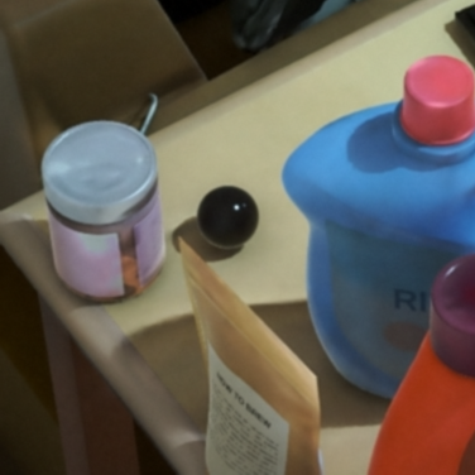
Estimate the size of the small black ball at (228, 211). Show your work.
Actual size ~ 4.8 cm
Edges: (228, 186), (228, 248)
Size in the image = 248 - 186 = 62 px
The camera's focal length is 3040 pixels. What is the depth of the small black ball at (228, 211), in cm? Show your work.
Depth = focal length * actual size / size in the image = 3040 * 4.8 / 62 = 235.4 cm
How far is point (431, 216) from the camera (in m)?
2.103
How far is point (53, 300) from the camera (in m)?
2.347
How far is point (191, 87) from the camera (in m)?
2.599
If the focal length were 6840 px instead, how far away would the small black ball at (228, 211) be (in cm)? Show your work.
Depth = focal length * actual size / size in the image = 6840 * 4.8 / 62 = 529.5 cm
